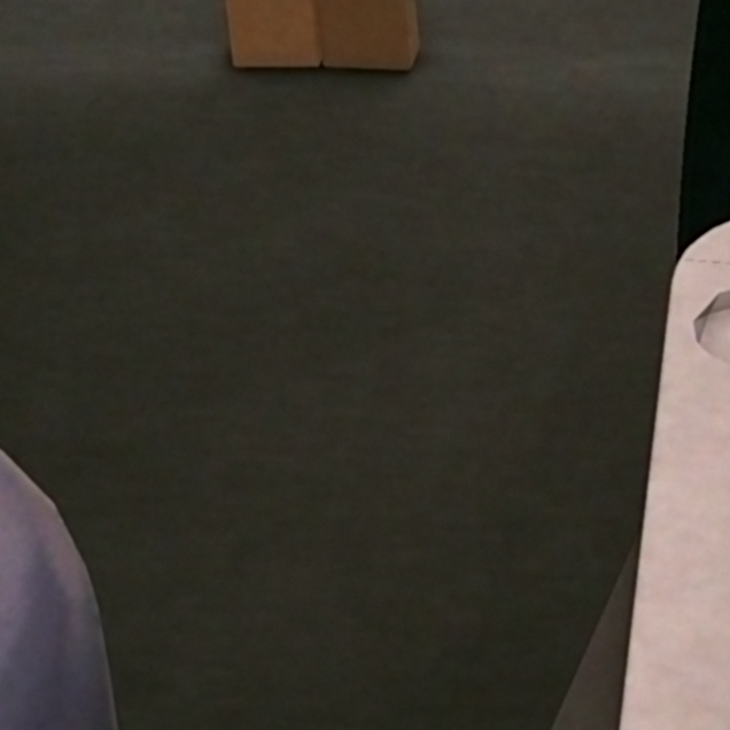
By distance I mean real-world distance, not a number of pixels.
Work out how far the spot at pixel (x=712, y=727) is from the spot at pixel (x=32, y=713).
Answer:
roughly 7.6 cm
What's the distance from my viewpoint to the spot at pixel (x=659, y=712)?
Answer:
roughly 57.9 cm
Which sits closer to the camera, the spot at pixel (x=32, y=713) or the spot at pixel (x=250, y=63), in this frame?
Answer:
the spot at pixel (x=32, y=713)
What depth would a depth sensor at the camera report for the spot at pixel (x=712, y=727)?
Answer:
roughly 57.6 cm
Compute the norm of the vector from the spot at pixel (x=722, y=700) to the spot at pixel (x=659, y=712).
Answer:
roughly 0.7 cm
the depth at the spot at pixel (x=722, y=700)?
Answer:
roughly 58.0 cm
